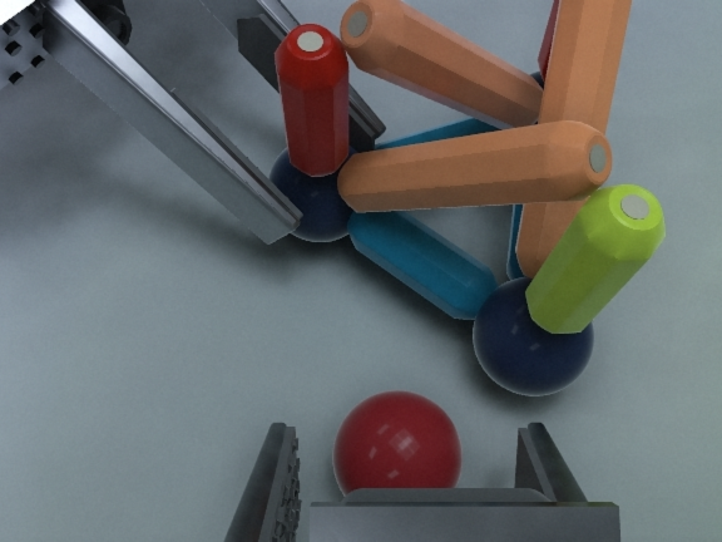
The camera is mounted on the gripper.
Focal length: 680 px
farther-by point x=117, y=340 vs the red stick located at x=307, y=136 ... 4 centimeters
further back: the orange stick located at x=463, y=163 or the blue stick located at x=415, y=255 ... the blue stick
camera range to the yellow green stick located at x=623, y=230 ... 13 centimeters
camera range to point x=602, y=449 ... 20 centimeters
